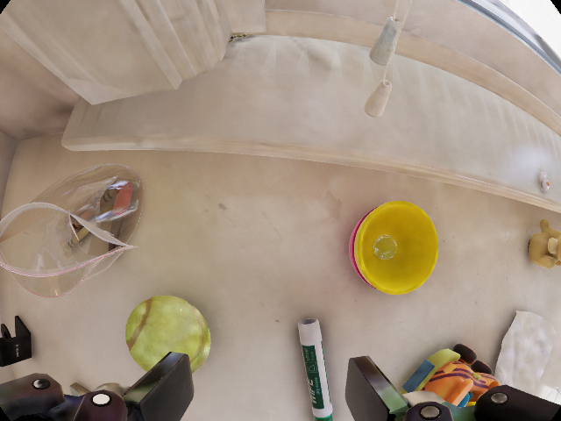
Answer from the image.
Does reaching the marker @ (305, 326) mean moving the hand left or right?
Pretty sure it's right.

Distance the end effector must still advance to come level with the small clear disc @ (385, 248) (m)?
0.071 meters or so.

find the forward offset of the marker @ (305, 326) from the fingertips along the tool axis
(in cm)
The marker @ (305, 326) is 7.8 centimeters ahead.

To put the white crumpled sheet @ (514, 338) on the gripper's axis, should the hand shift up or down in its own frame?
It's down in the gripper's frame.

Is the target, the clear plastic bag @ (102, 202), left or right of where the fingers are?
Looks like left.

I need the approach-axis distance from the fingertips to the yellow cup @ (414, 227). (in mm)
That'd be 64 millimeters.

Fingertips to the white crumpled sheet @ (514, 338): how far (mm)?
Looks like 301 millimeters.

